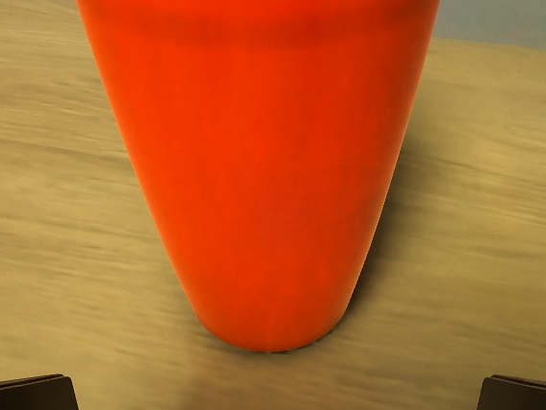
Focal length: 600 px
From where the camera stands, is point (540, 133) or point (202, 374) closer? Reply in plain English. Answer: Point (202, 374) is nearer.
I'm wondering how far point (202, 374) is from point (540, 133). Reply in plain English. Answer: Roughly 17.9 centimetres in a straight line.
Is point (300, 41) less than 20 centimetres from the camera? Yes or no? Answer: Yes.
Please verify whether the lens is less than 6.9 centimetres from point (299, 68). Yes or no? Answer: No.
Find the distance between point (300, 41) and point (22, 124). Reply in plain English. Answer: Somewhere around 20.8 centimetres.
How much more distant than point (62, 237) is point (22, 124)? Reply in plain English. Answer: The gap is 5.7 centimetres.
